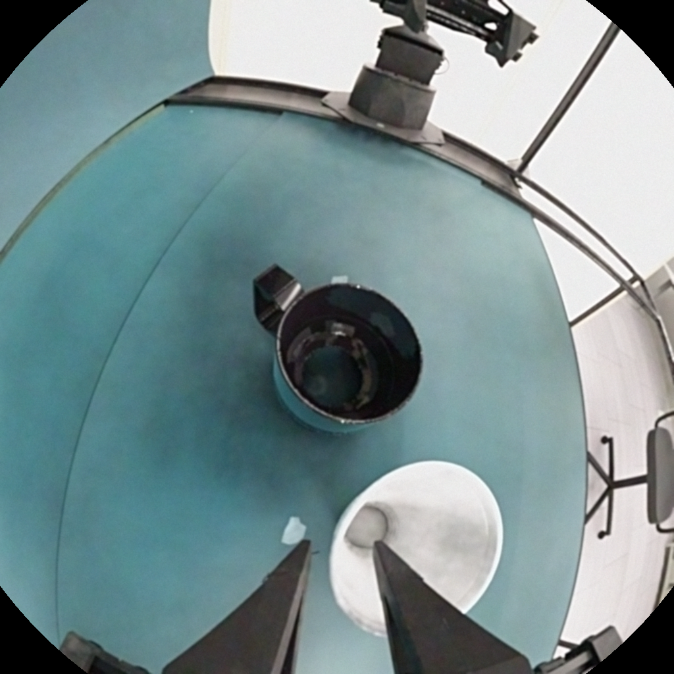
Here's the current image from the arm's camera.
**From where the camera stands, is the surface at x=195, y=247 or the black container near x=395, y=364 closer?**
the black container near x=395, y=364

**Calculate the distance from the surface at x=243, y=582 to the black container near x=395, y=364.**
16.7 cm

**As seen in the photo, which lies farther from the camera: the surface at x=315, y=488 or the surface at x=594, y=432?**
the surface at x=594, y=432

